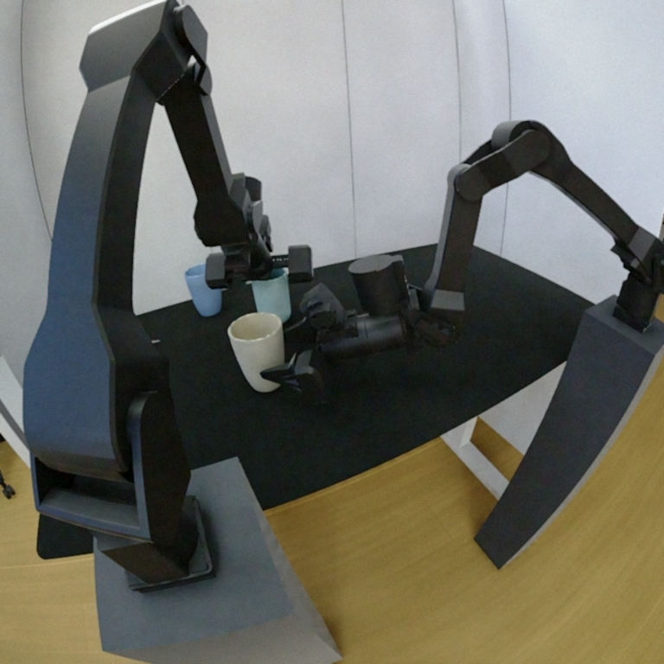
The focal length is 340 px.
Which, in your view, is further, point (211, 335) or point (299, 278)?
point (211, 335)

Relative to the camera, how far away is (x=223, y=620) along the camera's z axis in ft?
0.489

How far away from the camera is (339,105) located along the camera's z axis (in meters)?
0.738

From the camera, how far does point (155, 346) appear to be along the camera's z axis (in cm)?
17.0

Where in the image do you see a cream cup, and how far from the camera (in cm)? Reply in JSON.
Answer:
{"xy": [251, 344], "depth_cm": 44.9}

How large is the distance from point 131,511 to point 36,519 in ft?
5.027

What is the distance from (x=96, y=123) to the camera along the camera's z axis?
134mm

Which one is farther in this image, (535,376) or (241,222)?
(535,376)

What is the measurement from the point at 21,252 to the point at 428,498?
1313 millimetres

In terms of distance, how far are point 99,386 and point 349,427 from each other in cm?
36.4

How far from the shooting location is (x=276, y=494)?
0.361m

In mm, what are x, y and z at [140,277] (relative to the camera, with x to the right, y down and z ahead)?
(-480, -138, 751)

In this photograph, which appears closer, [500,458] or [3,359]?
[3,359]

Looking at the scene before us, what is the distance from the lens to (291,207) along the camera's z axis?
83.1 cm

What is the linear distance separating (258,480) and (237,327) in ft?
0.748

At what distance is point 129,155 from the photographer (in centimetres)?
14.9

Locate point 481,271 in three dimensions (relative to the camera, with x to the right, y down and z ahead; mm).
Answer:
(407, -164, 856)

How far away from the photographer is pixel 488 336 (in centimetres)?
60.0
